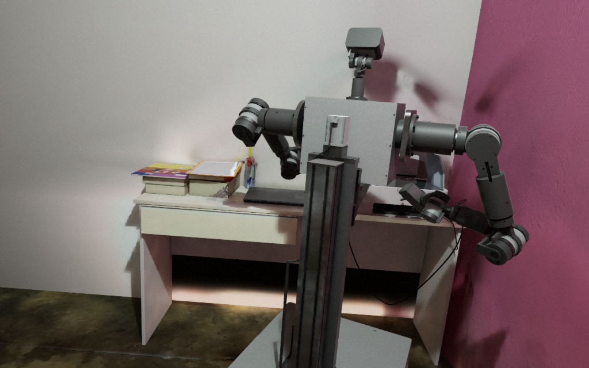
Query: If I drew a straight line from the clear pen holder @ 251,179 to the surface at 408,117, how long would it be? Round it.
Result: 4 ft
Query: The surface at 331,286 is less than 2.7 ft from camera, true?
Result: no
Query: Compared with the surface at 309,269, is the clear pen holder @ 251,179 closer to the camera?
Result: no
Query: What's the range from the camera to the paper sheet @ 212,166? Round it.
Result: 6 ft
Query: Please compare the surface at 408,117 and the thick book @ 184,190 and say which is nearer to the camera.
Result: the surface at 408,117
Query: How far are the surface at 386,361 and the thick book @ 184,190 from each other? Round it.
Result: 4 ft
